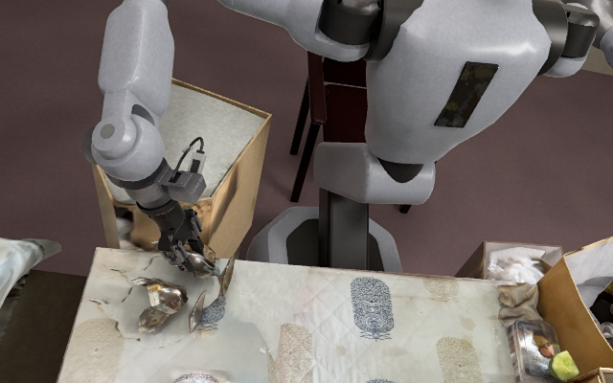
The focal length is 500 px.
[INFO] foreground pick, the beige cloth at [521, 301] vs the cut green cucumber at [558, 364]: cut green cucumber
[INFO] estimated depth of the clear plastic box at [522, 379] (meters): 0.955
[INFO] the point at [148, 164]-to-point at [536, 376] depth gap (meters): 0.243
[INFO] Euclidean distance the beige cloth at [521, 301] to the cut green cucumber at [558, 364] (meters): 0.178
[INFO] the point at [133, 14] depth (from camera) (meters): 0.739
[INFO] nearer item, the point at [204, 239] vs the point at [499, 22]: point at [499, 22]
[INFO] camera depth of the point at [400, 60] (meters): 0.822
